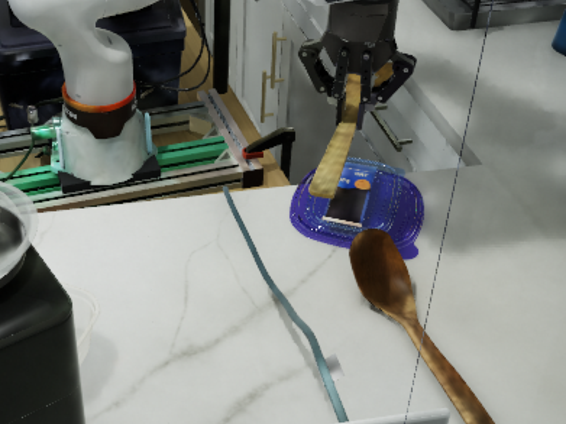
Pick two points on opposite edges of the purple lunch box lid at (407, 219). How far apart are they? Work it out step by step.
True span ≈ 3.5 cm
Opposite edges: (395, 217), (422, 222)
Span in pixels = √((422 - 395)² + (222 - 217)²) = 27 px
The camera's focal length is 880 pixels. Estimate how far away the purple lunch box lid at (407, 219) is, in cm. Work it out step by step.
Distance = focal length × true span / span in pixels = 880 × 3.5 / 27 = 114.1 cm
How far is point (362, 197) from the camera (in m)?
1.16
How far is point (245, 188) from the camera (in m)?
1.55
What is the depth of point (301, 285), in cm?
106.1
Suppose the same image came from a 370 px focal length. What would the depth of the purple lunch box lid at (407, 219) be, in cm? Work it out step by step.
Distance = focal length × true span / span in pixels = 370 × 3.5 / 27 = 48.0 cm
